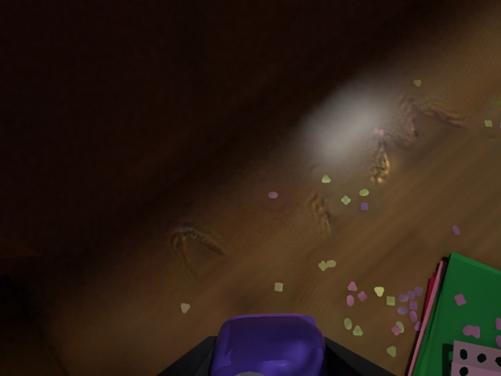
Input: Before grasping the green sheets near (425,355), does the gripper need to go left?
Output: no
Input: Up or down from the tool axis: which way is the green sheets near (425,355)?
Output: down
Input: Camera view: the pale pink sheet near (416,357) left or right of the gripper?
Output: right
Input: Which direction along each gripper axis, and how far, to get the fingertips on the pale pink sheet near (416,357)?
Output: 8.7 cm to the right, 4.6 cm down, 6.1 cm forward
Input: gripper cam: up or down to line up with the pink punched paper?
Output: down
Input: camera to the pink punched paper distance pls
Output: 13.2 cm
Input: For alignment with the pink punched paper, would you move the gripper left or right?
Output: right
